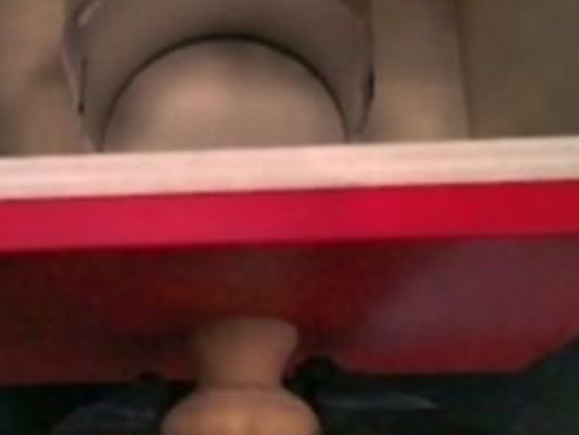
Identify whichever of the point at (261, 230) and the point at (420, 127) lies farther from the camera. -> The farther one is the point at (420, 127).
Give me the depth of the point at (57, 44). Measure in m. -> Roughly 0.20 meters.
How far away does the point at (237, 175) sit from the point where this was shot, in m? -> The camera is 0.10 meters from the point at (237, 175).
is the point at (435, 165) nearer to camera compared to the point at (333, 335) -> Yep.
Give the depth of the point at (398, 175) relative to the camera. Measure in m. -> 0.10 meters or so.
